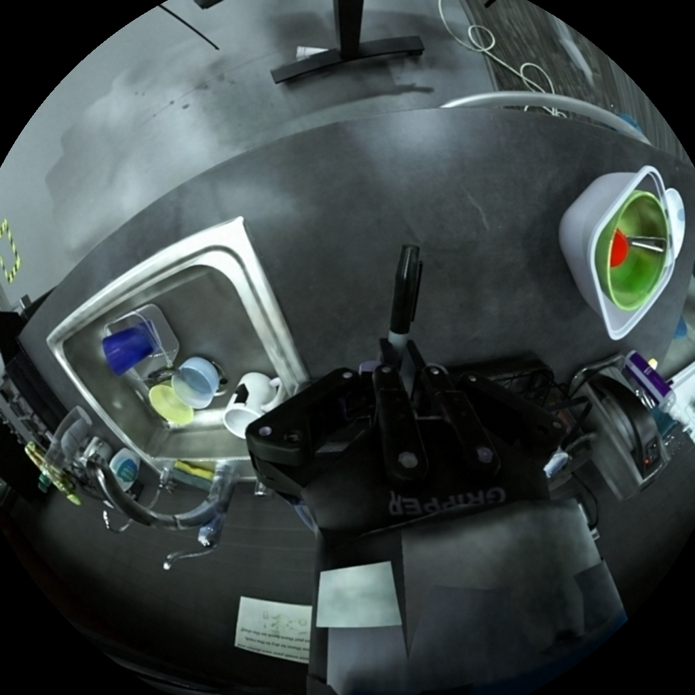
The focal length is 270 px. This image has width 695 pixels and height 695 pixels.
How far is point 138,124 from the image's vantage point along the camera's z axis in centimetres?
66.2

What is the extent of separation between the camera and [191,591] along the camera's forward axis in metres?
0.36

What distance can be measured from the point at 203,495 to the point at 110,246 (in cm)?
65.3

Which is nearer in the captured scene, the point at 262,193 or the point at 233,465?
the point at 262,193

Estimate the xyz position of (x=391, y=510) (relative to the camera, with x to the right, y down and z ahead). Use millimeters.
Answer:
(12, 43, 61)

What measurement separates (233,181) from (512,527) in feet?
0.99

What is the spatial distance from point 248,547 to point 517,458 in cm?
62.4

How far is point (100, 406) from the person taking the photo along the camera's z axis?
1.354 feet

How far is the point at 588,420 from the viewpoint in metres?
0.32

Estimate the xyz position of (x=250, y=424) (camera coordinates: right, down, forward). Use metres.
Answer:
(-0.033, 0.026, 0.086)

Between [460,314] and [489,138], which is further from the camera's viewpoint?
[460,314]

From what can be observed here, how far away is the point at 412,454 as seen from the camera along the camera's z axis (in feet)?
0.24

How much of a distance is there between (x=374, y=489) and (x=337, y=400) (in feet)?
0.18

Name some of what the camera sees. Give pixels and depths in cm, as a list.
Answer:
- light grey plastic container (578, 229): 18.2 cm
- blue cup (128, 348): 37.0 cm
- clear dish soap bottle (75, 430): 38.4 cm
- curved grey bar (516, 98): 19.8 cm

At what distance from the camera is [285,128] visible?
0.79 m

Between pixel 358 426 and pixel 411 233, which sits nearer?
pixel 411 233

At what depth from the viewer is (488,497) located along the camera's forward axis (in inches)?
2.46

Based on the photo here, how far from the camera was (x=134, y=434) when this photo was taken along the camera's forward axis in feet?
1.61
